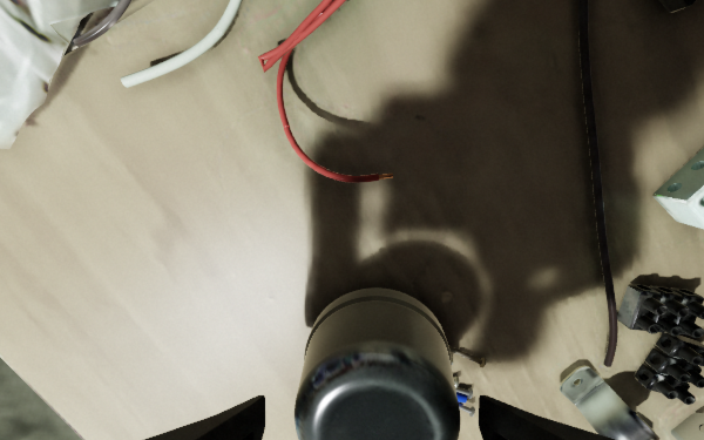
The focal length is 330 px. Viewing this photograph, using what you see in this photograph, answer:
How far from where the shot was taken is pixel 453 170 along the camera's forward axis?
0.15 metres

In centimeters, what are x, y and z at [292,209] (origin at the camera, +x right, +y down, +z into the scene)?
(-2.8, -0.5, 15.7)

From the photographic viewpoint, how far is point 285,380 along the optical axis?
0.599 feet

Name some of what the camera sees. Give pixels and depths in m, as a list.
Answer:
- metal clamp [627,421]: 0.160 m
- black cylindrical container [399,406]: 0.118 m
- dark wire [613,340]: 0.163 m
- red wire [279,100]: 0.132 m

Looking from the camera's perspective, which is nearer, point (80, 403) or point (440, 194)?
point (440, 194)

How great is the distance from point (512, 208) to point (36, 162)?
222 mm

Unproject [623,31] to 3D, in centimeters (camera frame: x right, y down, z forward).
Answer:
(11.3, -7.9, 13.3)

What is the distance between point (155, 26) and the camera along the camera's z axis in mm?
137

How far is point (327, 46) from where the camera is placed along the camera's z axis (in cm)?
13.8

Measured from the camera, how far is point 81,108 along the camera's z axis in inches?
5.80

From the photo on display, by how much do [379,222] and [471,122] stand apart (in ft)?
0.20

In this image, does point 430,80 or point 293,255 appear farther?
point 293,255

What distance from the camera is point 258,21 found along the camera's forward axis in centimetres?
13.6

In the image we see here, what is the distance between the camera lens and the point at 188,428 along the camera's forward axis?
95 mm

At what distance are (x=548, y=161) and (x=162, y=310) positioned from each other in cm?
20.4

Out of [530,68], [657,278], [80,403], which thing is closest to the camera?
[530,68]

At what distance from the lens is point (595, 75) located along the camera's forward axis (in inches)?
5.43

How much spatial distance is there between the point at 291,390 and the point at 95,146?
0.16 metres
